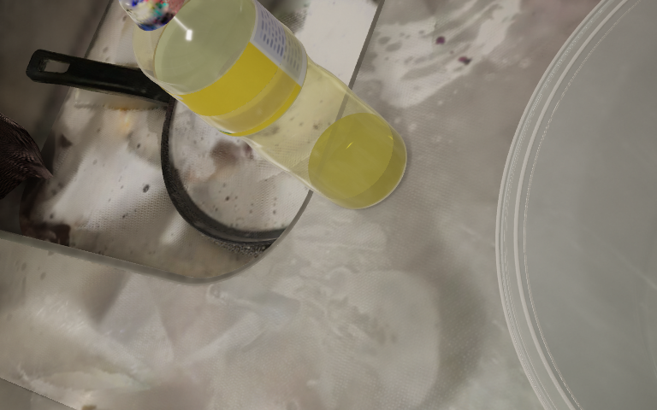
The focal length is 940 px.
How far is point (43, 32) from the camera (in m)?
1.05
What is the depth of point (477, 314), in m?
0.53
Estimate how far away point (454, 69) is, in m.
0.61
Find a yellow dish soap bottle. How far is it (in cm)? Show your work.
Location: (270, 106)
Edges: (225, 133), (299, 41)
Size in the image = √((299 − 225)² + (133 − 41)²) = 118 px
Real size ≈ 6.4 cm
Distance = focal length × real size ÷ size in the image = 940 × 6.4 ÷ 118 = 51.0 cm
